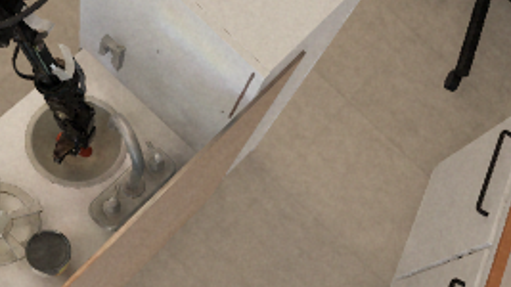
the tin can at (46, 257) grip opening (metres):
0.064
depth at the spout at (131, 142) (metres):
1.045
